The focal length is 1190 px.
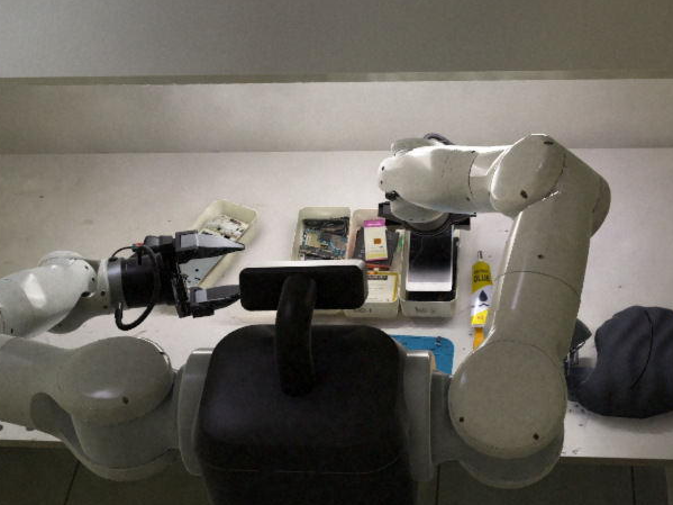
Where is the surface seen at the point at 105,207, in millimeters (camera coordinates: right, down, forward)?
(-403, -78, 2067)

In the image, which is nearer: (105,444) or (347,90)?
(105,444)

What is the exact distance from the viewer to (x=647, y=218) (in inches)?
75.13

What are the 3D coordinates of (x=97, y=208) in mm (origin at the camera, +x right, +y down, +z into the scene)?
(-417, -76, 2067)

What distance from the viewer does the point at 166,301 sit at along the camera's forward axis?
1.644 m

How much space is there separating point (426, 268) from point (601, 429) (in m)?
0.375

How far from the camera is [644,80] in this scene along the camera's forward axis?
1.929 m

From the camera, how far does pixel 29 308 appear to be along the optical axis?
4.960ft

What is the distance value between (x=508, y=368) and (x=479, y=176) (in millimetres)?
333

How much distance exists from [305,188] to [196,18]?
419 millimetres

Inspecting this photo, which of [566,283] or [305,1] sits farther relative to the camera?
[305,1]

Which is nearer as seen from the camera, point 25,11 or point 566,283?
point 566,283

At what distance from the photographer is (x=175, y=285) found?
1.660 meters

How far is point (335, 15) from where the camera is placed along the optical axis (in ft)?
5.578

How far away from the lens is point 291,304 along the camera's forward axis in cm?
110.8

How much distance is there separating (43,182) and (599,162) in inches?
38.64

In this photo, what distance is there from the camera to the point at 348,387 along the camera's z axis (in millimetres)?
1131
